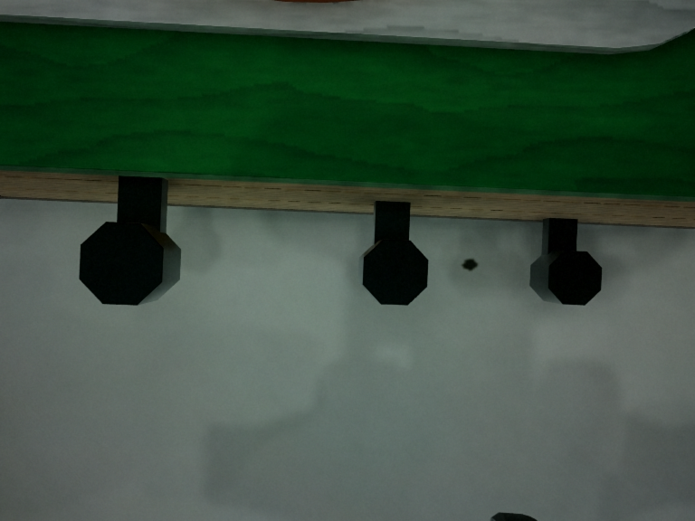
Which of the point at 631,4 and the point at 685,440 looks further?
the point at 685,440

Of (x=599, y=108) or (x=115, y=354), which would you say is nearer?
(x=599, y=108)

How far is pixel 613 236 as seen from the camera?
0.227 m

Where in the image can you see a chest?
(521, 129)

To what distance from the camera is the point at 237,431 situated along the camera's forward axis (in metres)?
0.223

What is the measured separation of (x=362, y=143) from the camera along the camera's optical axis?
0.366ft

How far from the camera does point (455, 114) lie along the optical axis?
0.367ft

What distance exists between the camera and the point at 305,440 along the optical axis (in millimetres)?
224

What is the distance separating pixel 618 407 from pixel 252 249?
0.122 metres

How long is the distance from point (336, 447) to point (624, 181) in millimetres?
138

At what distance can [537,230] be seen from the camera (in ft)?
0.743

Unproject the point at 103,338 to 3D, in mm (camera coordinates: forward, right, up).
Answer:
(221, -72, -23)

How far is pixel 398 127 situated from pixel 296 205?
0.088 metres

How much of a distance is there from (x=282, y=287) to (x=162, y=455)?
0.202 ft

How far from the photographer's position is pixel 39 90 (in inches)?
4.30

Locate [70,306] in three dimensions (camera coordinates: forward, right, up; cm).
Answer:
(22.0, -8.2, -1.4)

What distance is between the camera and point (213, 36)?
0.362ft

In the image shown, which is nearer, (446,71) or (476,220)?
(446,71)
